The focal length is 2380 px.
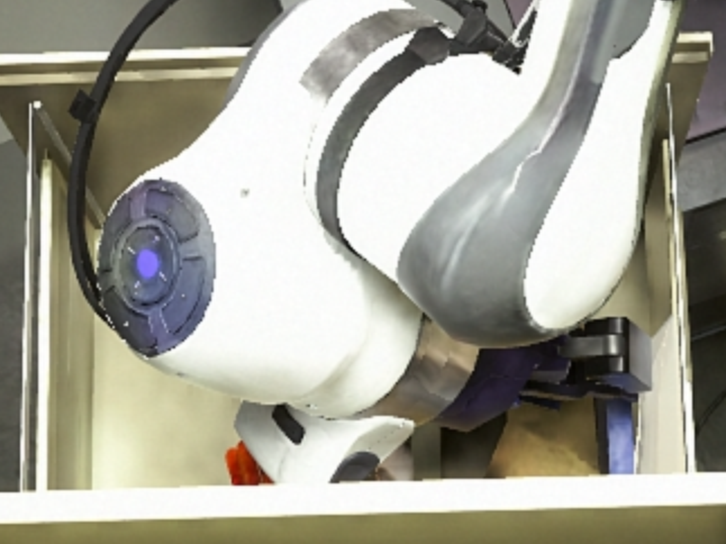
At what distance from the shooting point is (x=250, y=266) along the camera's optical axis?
3.043 ft

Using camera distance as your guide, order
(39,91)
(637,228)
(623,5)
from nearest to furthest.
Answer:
(623,5)
(637,228)
(39,91)

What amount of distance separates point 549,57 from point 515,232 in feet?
0.218

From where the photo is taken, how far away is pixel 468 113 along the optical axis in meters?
0.906

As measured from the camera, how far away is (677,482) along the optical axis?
0.741 metres

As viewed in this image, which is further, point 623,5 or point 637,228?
point 637,228

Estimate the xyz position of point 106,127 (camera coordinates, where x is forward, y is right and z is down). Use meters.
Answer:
(1.204, -0.130, -0.073)

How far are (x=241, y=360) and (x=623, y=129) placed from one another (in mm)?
178

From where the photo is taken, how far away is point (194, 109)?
1178mm

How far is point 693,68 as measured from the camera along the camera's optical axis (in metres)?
1.133

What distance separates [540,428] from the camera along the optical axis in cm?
124.5

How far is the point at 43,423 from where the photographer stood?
3.947 feet

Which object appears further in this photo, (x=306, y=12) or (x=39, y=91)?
(x=39, y=91)

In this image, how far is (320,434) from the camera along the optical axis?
3.454ft

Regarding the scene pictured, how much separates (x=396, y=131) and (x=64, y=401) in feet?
1.368

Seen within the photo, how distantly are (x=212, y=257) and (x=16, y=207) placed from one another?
5.228ft

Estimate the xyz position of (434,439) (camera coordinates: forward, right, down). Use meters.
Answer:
(1.364, 0.041, 0.096)

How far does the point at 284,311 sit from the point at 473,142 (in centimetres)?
10.8

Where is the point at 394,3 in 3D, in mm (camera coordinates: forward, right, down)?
(972, 13, -110)

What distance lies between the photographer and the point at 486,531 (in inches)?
31.08

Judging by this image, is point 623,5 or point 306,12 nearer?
point 623,5

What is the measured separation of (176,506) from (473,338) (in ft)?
0.678

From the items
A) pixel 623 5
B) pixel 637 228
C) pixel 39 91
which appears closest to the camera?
pixel 623 5
